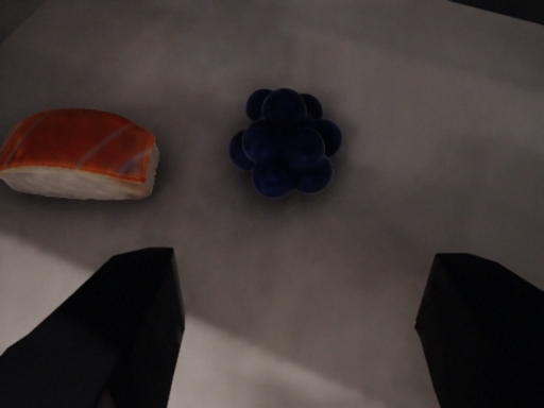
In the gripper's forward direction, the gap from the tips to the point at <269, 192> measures 6.4 centimetres.
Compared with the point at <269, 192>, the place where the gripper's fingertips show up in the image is lower.
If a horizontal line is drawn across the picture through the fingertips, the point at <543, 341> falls below it.
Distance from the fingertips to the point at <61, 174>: 10.5 centimetres.
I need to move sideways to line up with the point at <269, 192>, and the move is 0.8 centimetres to the left.
